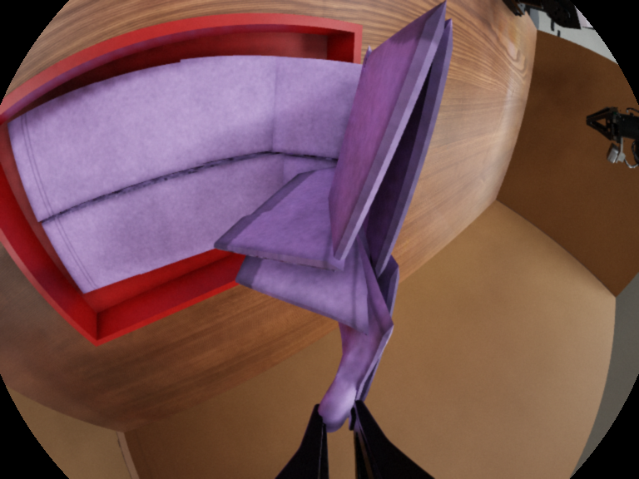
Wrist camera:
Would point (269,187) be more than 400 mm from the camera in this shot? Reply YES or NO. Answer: NO
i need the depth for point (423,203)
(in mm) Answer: 434 mm
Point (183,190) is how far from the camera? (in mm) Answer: 160 mm
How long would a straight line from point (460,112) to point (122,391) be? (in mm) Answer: 760 mm
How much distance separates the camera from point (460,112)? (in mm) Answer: 339 mm
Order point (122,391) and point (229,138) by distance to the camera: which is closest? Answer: point (229,138)
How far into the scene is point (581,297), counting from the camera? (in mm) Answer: 477 mm
